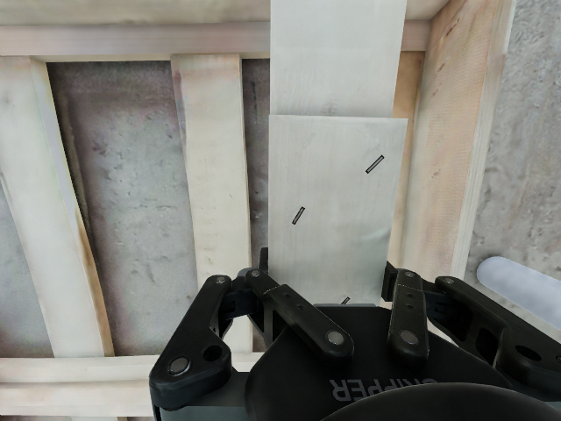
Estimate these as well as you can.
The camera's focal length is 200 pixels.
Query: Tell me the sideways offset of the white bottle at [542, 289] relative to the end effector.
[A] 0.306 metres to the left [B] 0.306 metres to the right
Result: [B] 0.306 metres to the right
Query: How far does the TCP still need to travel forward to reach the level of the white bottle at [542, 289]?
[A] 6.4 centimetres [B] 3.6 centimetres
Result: [A] 6.4 centimetres
